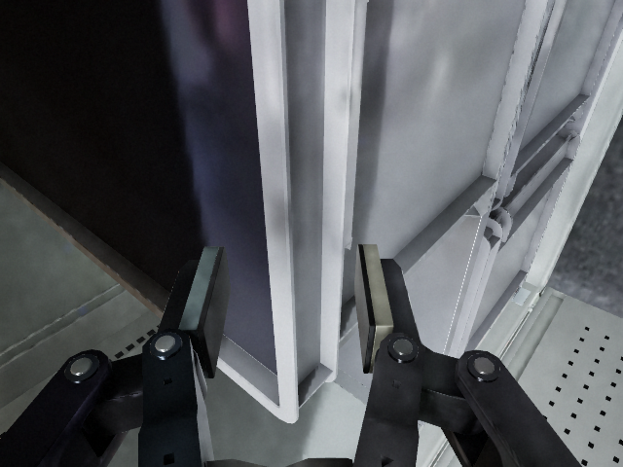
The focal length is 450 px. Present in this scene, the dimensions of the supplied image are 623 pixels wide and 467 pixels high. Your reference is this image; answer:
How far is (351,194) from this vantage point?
23.1 cm

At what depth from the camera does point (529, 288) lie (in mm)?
1089

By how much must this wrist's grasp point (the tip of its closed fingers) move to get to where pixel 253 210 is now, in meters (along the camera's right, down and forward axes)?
(-0.023, -0.022, 0.078)

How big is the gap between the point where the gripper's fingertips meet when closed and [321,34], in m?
0.10

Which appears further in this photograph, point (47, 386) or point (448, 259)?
point (448, 259)

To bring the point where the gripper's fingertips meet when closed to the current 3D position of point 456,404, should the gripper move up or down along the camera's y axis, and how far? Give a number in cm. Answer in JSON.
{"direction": "down", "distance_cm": 3.1}

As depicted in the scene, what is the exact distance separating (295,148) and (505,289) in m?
0.90

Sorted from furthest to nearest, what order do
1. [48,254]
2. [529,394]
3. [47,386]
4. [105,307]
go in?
1. [105,307]
2. [529,394]
3. [48,254]
4. [47,386]

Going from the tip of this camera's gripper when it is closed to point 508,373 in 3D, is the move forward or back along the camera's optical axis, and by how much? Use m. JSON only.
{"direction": "back", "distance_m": 0.050}

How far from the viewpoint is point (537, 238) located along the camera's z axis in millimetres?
963

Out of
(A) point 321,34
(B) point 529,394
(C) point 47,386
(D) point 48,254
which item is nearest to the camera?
(C) point 47,386

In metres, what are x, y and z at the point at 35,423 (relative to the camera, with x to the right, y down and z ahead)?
(-0.059, 0.041, 0.096)

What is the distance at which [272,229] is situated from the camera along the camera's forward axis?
0.674 feet

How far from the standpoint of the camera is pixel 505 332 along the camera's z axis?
984 millimetres

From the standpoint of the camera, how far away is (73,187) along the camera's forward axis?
1.361 feet

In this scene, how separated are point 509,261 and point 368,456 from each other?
0.85 m

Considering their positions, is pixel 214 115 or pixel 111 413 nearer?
pixel 111 413

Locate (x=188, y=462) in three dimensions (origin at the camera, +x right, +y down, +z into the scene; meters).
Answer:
(-0.023, 0.043, 0.085)

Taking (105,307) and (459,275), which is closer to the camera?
(459,275)

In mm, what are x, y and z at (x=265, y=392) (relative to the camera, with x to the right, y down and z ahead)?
(-32, 110, 313)

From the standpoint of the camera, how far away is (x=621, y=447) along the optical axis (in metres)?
0.76

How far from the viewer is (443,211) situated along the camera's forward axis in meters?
0.41

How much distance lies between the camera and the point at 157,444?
8.8 centimetres

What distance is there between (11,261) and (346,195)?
0.72 m

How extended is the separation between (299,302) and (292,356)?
31 millimetres

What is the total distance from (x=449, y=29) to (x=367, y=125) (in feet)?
0.30

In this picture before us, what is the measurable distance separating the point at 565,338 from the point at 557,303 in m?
0.12
